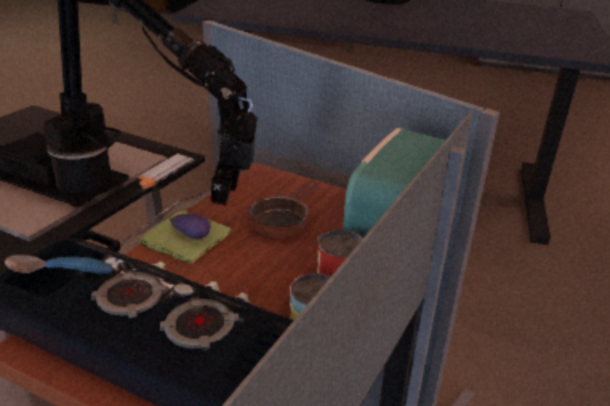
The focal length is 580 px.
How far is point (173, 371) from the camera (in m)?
0.645
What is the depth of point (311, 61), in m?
1.119
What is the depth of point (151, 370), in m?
0.645
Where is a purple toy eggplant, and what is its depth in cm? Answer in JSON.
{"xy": [186, 222], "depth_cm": 89.6}
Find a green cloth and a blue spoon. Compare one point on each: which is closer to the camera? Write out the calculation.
Green cloth: at (167, 235), depth ≈ 92.1 cm
Blue spoon: at (21, 261), depth ≈ 77.8 cm
Depths: 77.8 < 92.1
Closer: blue spoon
